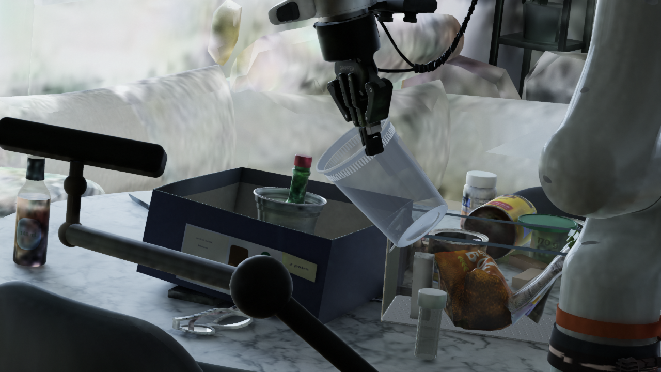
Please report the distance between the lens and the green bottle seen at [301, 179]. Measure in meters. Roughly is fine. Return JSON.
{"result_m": 3.3}
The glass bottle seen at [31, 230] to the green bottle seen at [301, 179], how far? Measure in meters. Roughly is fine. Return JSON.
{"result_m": 0.4}
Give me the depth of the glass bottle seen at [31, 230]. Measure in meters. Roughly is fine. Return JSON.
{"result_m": 3.3}
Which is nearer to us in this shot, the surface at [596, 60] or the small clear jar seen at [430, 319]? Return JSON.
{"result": "surface at [596, 60]"}
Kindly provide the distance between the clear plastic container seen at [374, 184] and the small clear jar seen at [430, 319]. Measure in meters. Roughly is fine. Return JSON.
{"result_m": 0.2}
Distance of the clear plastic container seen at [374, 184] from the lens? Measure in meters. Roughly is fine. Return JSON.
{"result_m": 3.0}
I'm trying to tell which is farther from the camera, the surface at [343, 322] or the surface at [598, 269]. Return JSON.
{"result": "surface at [343, 322]"}
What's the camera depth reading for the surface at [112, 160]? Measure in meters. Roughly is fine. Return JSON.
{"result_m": 2.4}
